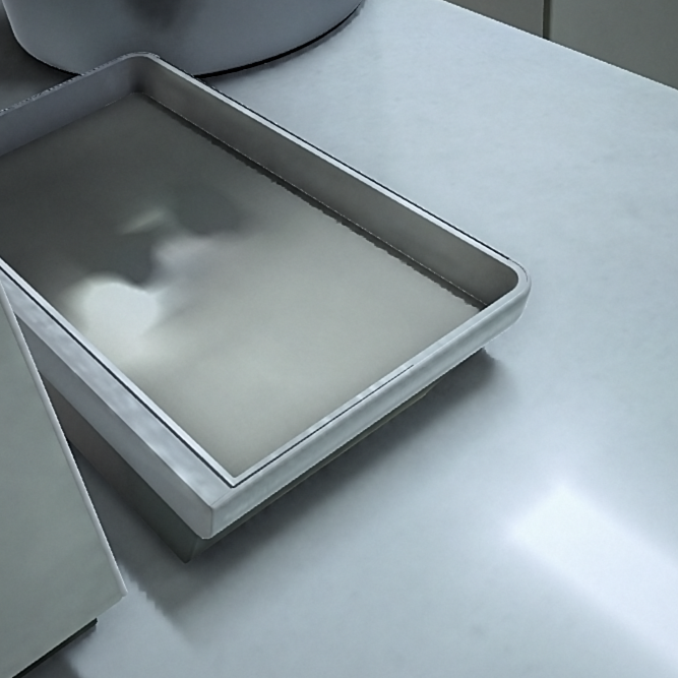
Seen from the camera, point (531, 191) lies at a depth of 31cm.
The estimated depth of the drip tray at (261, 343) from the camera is 25cm.
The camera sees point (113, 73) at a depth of 34cm.
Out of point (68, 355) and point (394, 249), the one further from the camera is point (394, 249).
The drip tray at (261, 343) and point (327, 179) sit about 6cm from each other.
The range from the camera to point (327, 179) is 29cm.
